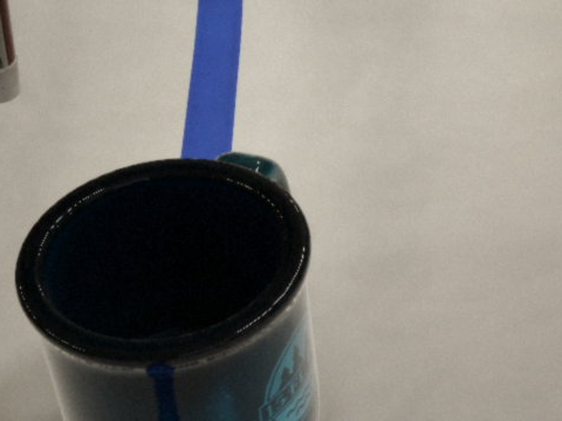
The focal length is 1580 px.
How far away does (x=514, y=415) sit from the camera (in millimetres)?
599

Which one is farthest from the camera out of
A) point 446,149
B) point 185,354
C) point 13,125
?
point 13,125

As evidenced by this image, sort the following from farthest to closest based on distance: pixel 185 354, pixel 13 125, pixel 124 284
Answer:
pixel 13 125 > pixel 124 284 > pixel 185 354

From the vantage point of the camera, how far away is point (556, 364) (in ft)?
2.023

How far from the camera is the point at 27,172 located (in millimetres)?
743

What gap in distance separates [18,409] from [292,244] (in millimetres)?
152

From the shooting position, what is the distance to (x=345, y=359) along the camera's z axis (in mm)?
630

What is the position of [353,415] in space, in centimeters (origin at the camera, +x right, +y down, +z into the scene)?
(2.8, 7.9, 60.7)

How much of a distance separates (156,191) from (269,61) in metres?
0.219

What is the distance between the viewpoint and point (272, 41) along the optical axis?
80.4 cm

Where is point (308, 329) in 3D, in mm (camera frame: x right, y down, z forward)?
(10, 42, 564)

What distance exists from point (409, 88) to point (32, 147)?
0.183 metres

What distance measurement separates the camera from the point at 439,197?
0.699 metres

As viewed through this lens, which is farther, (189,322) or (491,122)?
(491,122)

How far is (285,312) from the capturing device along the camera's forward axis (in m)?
0.532

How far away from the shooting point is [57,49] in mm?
818

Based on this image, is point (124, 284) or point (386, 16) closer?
point (124, 284)

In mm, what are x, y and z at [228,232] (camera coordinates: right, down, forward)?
(-20, 8, 593)

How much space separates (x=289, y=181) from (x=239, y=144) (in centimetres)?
3.8

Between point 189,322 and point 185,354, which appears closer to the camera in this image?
point 185,354

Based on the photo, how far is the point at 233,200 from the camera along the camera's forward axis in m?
0.581

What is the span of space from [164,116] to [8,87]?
146 mm

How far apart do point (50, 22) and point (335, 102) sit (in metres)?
0.174
